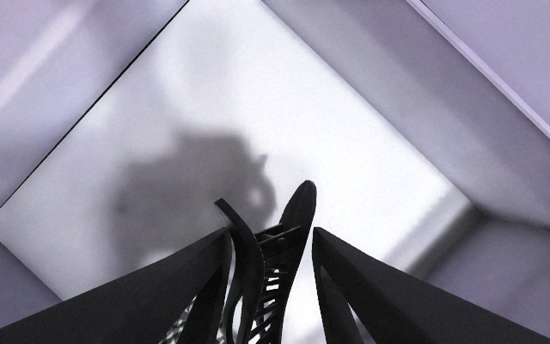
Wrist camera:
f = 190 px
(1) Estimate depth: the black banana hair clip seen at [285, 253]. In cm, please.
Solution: 7
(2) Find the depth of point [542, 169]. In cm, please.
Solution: 7
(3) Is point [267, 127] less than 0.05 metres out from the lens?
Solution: no
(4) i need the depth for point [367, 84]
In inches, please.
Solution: 4
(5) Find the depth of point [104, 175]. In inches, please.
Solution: 5
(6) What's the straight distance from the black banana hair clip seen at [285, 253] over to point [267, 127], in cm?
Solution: 7
